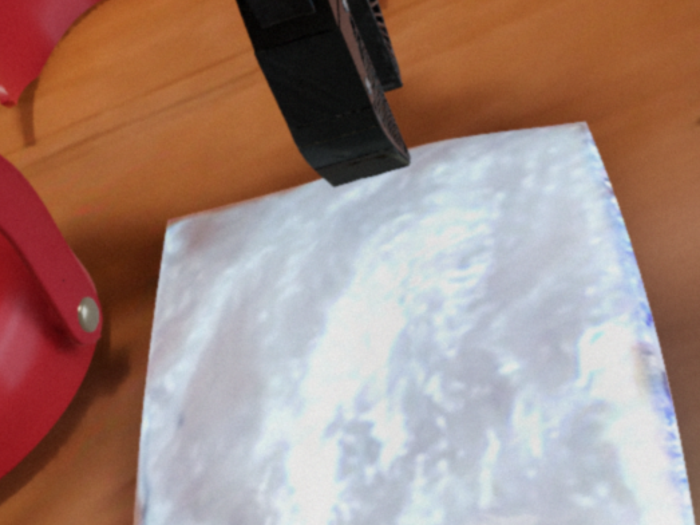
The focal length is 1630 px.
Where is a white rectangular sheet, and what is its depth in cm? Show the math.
Pixel: (481, 318)
Opposite edges: (136, 479), (658, 340)
Apparent size = √((658 - 136)² + (479 - 340)²) = 540 px
Physical size ≈ 15.6 cm
Distance = focal length · physical size / apparent size = 1630 · 15.6 / 540 = 47.1 cm
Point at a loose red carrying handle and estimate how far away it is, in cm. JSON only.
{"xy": [28, 18], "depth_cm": 65.8}
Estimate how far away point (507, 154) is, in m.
0.522
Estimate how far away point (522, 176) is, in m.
0.514
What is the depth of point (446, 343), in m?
0.468
